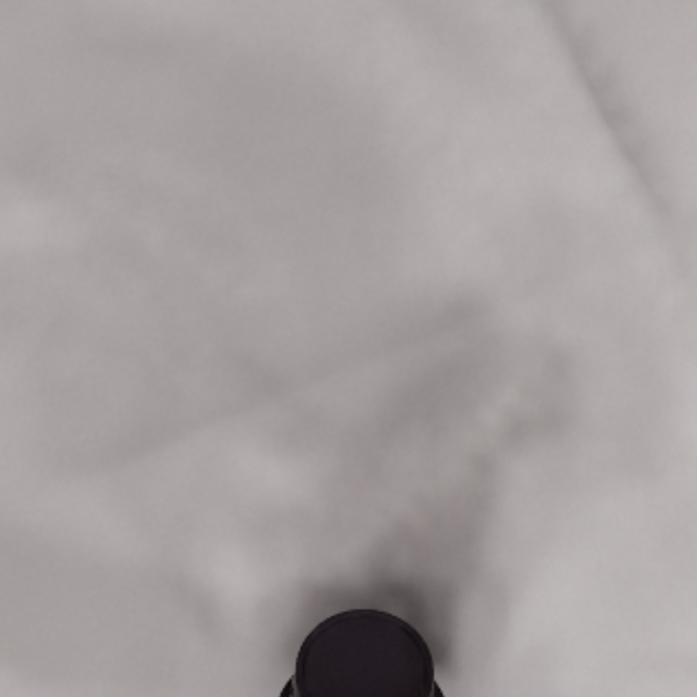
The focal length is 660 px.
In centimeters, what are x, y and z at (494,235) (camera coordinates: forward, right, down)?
(13.9, 3.1, -2.5)

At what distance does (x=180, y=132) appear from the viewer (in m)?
0.146

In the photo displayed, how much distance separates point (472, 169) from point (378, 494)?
7.3 centimetres

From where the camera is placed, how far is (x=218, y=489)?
0.139m

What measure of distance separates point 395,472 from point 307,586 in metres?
0.033

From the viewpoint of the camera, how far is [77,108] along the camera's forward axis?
0.146 m

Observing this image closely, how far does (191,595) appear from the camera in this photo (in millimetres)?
138

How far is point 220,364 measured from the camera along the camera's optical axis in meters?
0.137

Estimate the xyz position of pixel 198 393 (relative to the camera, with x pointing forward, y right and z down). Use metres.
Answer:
(0.139, -0.032, 0.009)

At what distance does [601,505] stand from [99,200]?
130 millimetres

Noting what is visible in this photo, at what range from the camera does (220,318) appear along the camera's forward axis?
13.6 centimetres

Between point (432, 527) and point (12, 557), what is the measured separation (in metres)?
0.101

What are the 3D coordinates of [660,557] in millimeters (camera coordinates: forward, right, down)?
(133, 72, 47)

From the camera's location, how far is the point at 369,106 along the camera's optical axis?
0.145 meters

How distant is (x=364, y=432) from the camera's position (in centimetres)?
13.6

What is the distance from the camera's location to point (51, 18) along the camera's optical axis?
0.151m

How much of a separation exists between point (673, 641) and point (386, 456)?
0.084 metres

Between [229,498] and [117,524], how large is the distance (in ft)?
0.091
